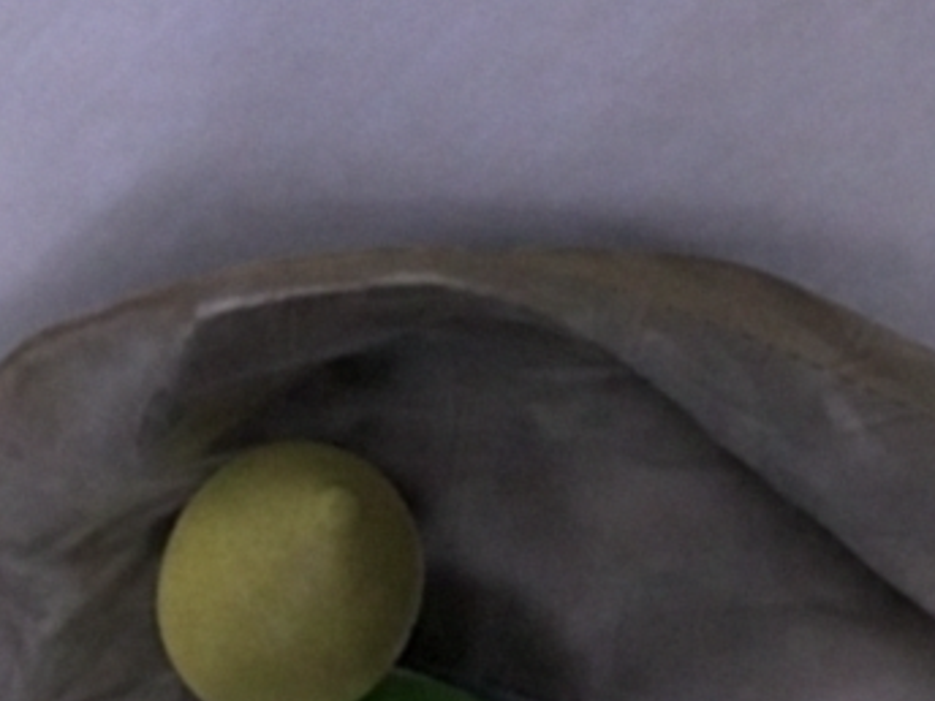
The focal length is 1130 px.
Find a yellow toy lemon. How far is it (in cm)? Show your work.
Location: (322, 604)
Edge pixels: (187, 687), (391, 483)
Apparent span = √((391 - 187)² + (687 - 483)²) = 288 px
Physical span ≈ 3.5 cm
Depth = focal length · physical span / apparent span = 1130 · 3.5 / 288 = 13.7 cm
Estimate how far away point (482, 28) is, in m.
0.136
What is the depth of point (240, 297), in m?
0.116
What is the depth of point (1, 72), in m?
0.151
